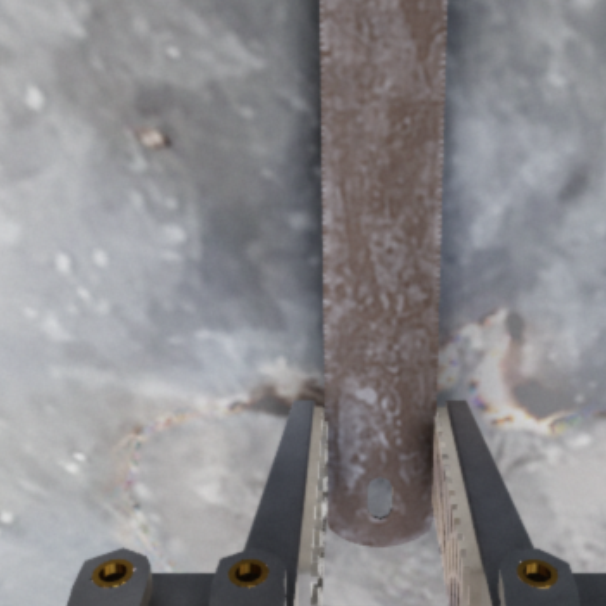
- How far away does the flat metal bar at (380, 83) sit from the point where this was shot? Measure in inches. A rough figure will do. Tell me briefly.
- Depth: 6 inches.
- Please report the distance between the lens and the spot at (560, 463). Measure in inches. A rough figure will do. Tell me briefly.
- Maybe 8 inches.
- distance camera the spot at (42, 211)
Measure in inches. A rough figure will do. Tell me briefly.
- Around 7 inches.
- What distance separates the spot at (370, 470) from the camera? Measure in inches. A rough figure will do. Answer in a sentence.
- It's roughly 7 inches from the lens.
- Checking: how far is the spot at (227, 66) from my camera right now? Measure in inches. A rough figure will do. Answer in a sentence.
- I'd say 7 inches.
- I need to know if the spot at (334, 425) is closer than 4 inches to the camera. (yes/no)
- No.
- Work out how far the spot at (227, 66) is from the spot at (370, 470). Measure in inches. A rough figure will do. Answer in a sentence.
- I get 4 inches.
